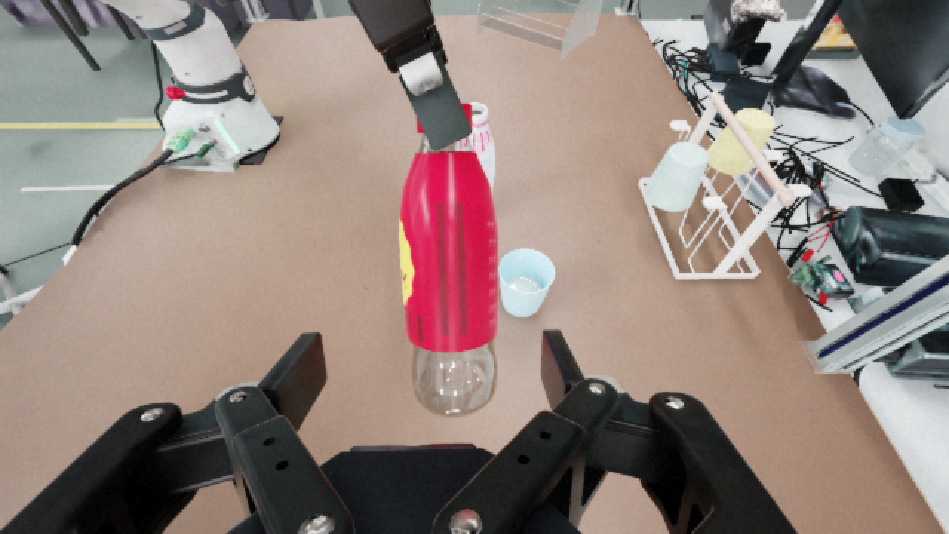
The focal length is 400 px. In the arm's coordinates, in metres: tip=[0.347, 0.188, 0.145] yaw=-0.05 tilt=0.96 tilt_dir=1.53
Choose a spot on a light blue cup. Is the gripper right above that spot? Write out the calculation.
Light blue cup: at (524, 275)
Going straight down, the gripper lands at: (445, 401)
Offset right in the picture ≈ 0.099 m
Offset up in the picture ≈ 0.274 m
Picture right, in the arm's axes = (cos(yaw), sin(yaw)) = (cos(-0.05), sin(-0.05)) = (0.999, -0.050)
Picture up, in the arm's axes = (-sin(yaw), cos(yaw)) = (0.050, 0.999)
Move = offset right * picture right + offset up * picture up = 0.099 * (0.999, -0.050) + 0.274 * (0.050, 0.999) = (0.113, 0.269) m
New position = tip + move = (0.347, 0.188) + (0.113, 0.269) = (0.460, 0.457) m
Distance to move = sqrt(0.113^2 + 0.269^2) = 0.292 m
Lined up (within 0.02 m)? 0.292 >= 0.02, so no
